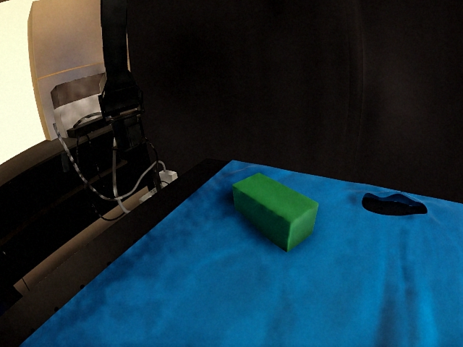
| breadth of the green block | 0.037 metres |
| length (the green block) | 0.067 metres |
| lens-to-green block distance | 0.118 metres |
